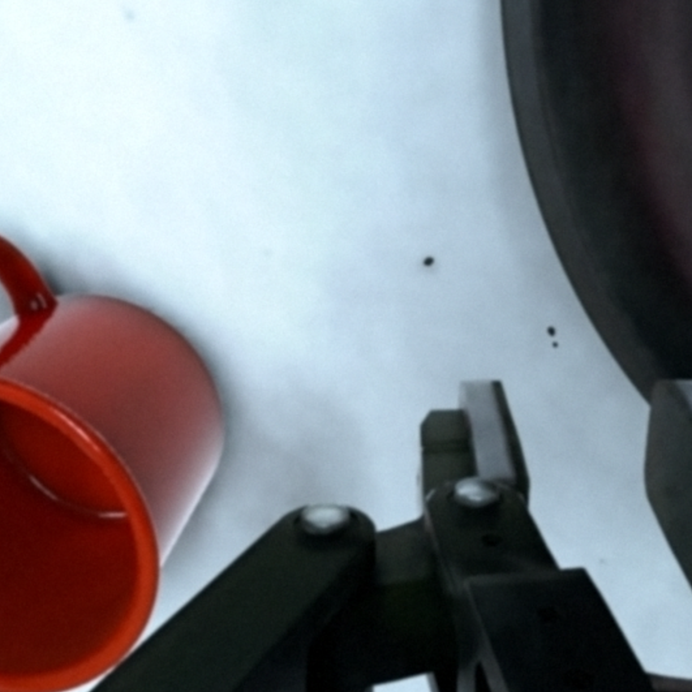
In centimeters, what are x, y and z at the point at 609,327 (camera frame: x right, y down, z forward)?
(6.0, -0.4, 23.1)

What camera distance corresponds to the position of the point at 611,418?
0.302 meters

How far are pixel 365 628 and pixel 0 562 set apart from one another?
0.222 m

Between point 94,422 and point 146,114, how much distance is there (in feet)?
0.312

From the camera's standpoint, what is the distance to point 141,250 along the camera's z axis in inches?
12.19

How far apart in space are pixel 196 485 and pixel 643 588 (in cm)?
14.2

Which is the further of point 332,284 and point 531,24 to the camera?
point 332,284

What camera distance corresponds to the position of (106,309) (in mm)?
303

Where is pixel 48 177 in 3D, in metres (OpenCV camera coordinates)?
(-0.087, -0.049, 0.307)

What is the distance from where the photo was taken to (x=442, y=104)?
0.279 metres

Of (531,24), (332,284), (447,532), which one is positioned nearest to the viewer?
(447,532)

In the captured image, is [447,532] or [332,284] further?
[332,284]

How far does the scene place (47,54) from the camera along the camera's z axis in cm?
29.4

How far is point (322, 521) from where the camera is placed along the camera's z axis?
117mm

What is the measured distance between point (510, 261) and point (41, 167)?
13.9 centimetres

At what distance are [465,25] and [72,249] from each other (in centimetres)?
13.3

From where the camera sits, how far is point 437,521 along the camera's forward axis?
0.393ft

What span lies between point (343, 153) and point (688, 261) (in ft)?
0.322

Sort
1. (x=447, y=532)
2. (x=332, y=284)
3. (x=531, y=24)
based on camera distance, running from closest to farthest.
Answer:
(x=447, y=532) < (x=531, y=24) < (x=332, y=284)

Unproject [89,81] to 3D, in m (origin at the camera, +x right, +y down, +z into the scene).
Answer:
(-0.072, -0.075, 0.294)

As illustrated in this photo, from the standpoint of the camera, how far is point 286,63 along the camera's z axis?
28.3 cm

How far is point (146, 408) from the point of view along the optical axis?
27.3 centimetres
